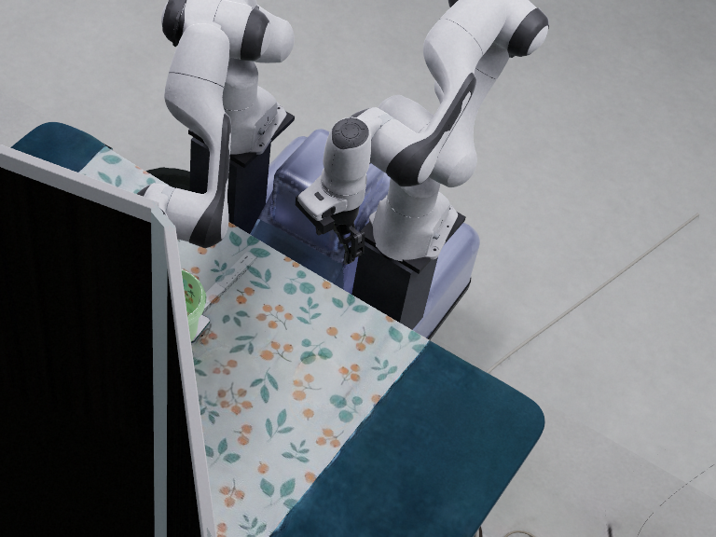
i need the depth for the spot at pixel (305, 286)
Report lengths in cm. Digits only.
317
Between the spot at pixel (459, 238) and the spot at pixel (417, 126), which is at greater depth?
spot at pixel (459, 238)
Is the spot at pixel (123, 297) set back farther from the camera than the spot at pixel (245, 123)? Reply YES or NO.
NO
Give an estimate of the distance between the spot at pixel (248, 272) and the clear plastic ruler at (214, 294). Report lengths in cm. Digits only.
10
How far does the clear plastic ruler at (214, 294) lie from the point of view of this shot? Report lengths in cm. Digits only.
313
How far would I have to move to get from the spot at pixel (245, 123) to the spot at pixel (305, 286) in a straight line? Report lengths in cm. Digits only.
43
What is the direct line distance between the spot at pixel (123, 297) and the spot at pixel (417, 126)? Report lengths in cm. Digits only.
101
